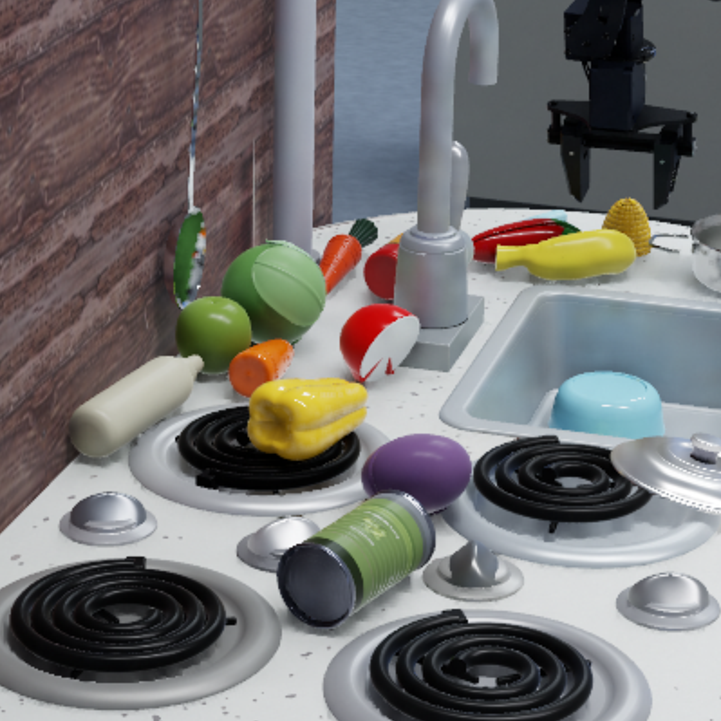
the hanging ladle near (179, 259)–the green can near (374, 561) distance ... 0.38 m
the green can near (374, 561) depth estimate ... 1.25 m
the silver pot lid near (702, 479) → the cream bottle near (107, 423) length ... 0.33 m
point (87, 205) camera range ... 1.42 m
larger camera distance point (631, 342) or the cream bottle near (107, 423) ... Point (631, 342)
